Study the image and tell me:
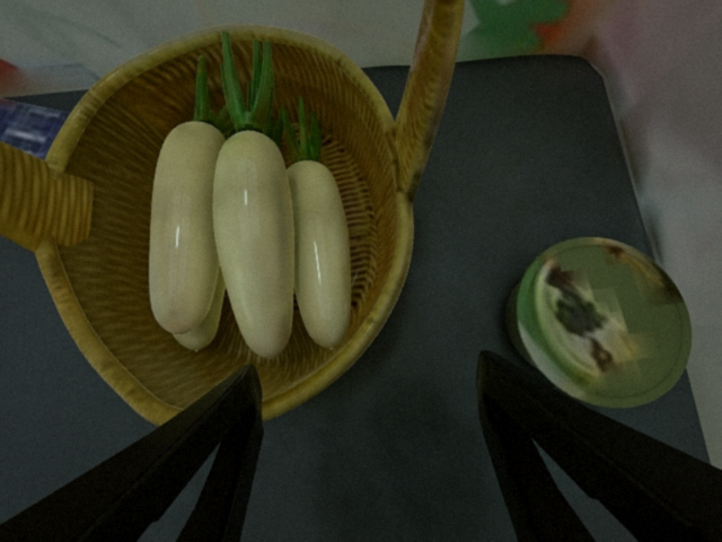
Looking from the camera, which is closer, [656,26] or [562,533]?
[562,533]

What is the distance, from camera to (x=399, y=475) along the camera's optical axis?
232 mm

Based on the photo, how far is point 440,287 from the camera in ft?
0.86

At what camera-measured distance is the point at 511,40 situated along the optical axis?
29.3cm

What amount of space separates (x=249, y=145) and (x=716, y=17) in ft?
1.15

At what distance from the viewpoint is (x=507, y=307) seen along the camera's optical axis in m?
0.25

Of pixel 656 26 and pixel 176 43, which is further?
pixel 656 26

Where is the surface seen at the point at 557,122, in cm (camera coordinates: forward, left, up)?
(29.4, -19.3, 14.5)

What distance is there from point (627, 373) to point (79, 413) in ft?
1.36

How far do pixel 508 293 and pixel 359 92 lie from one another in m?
0.20

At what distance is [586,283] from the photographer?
21.0cm

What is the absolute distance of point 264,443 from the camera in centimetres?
23.9

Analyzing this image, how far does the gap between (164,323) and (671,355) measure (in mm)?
323

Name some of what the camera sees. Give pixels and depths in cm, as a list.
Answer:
- round green container [595,317]: 20.5 cm
- white radish [323,259]: 20.5 cm

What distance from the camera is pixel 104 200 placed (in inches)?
9.00

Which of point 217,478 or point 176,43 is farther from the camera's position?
point 176,43

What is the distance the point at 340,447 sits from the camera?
0.778 feet

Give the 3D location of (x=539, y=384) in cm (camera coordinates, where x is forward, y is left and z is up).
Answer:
(7.3, -4.3, -2.7)
